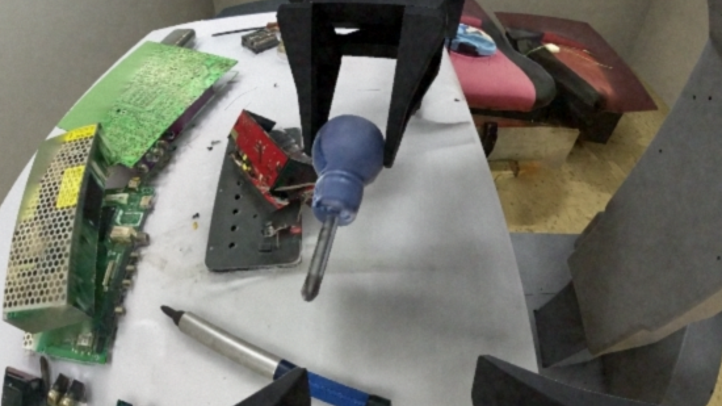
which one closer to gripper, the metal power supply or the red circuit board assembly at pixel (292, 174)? red circuit board assembly
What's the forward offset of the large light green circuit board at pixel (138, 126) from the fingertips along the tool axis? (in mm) 241
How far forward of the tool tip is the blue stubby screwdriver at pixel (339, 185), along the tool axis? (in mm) 73
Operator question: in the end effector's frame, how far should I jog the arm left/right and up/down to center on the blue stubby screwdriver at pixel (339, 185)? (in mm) 19 left, 43 up
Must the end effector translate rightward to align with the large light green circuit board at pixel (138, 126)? No.
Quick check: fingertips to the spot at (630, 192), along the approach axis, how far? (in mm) 245
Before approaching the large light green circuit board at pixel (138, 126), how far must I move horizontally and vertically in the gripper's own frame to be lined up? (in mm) 267 left, 102 up
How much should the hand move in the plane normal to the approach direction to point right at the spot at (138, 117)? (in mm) 276 left, 114 up
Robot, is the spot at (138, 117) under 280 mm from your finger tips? No.
